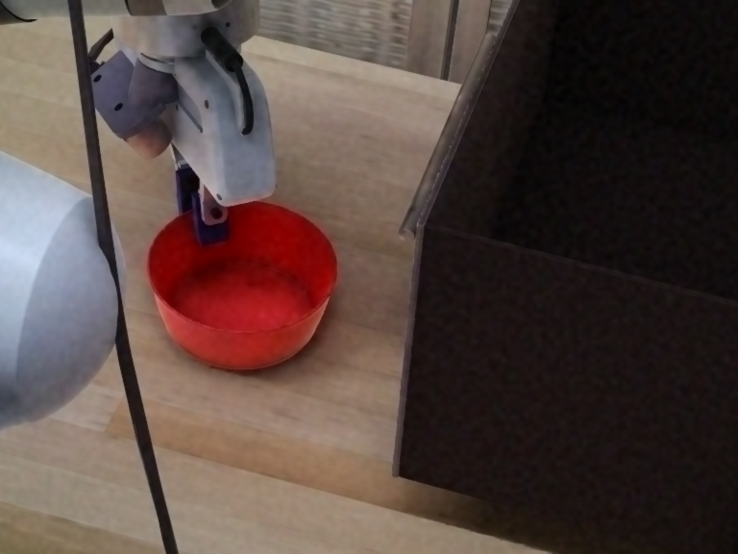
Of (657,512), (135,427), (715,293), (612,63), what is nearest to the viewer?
(135,427)

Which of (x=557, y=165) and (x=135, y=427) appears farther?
(x=557, y=165)

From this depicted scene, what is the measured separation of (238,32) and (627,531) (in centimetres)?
36.7

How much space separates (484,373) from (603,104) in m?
0.365

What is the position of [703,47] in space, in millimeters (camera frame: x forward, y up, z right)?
(1347, 150, 219)

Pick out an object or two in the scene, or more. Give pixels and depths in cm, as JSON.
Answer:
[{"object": "red bowl", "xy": [254, 309], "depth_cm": 131.6}]

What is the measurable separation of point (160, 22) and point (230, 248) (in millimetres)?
192

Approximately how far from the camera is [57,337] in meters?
0.790

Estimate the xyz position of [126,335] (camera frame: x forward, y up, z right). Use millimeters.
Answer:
(828, -23, -97)

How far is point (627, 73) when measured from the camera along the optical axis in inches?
54.33

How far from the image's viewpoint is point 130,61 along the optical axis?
4.261 ft

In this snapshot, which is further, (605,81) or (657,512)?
(605,81)

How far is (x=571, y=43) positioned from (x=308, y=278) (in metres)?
0.239

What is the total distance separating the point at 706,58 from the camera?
4.436 ft

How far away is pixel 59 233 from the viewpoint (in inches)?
31.15

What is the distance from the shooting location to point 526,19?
3.984 feet

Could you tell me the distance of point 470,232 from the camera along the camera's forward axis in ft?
3.971

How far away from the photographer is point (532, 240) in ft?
4.314
